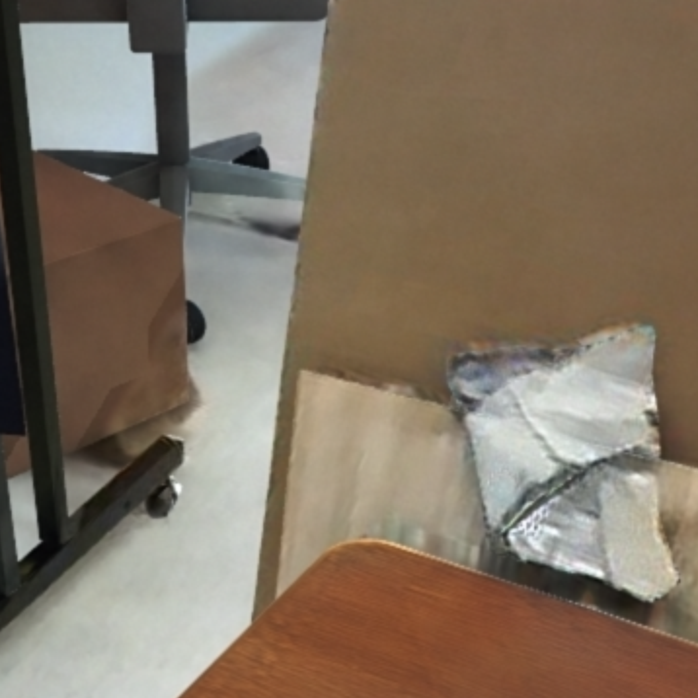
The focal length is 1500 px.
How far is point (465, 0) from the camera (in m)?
0.318
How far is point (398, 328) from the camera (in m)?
0.347
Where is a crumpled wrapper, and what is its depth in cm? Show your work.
Location: (615, 515)
Edges: (550, 349), (582, 574)
Size in pixels = sqrt((582 - 550)**2 + (574 - 349)**2) = 227 px
Actual size ~ 5.0 cm
Depth = focal length * actual size / size in pixels = 1500 * 5.0 / 227 = 33.0 cm
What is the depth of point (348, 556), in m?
0.334
